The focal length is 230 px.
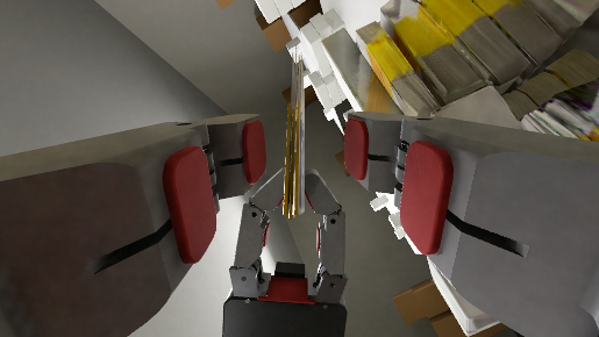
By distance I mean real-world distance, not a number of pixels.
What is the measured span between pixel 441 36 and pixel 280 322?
15.50 inches

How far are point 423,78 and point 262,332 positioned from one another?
0.37 m

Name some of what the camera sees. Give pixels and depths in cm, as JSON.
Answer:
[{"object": "flat carton", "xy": [287, 145], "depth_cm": 14.2}]

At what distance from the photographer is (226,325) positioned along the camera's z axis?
0.895 feet

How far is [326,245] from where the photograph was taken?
0.26 m

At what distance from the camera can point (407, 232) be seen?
72 mm

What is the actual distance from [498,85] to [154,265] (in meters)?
0.33

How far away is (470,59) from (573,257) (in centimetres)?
30.1

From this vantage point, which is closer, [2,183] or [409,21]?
[2,183]

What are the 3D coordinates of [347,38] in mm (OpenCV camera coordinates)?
(80, -212, 381)

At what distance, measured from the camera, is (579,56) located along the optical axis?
26.4 centimetres

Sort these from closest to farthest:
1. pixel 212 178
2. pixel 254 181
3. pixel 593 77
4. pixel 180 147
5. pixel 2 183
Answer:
1. pixel 2 183
2. pixel 180 147
3. pixel 212 178
4. pixel 254 181
5. pixel 593 77

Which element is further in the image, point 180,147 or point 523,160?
point 180,147

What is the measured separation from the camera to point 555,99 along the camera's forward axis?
0.669 ft

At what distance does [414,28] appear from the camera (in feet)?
0.97

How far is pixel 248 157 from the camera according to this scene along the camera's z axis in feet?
0.36

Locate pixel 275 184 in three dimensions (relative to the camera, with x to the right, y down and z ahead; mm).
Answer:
(-25, 17, 249)

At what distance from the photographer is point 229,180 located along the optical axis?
108 millimetres
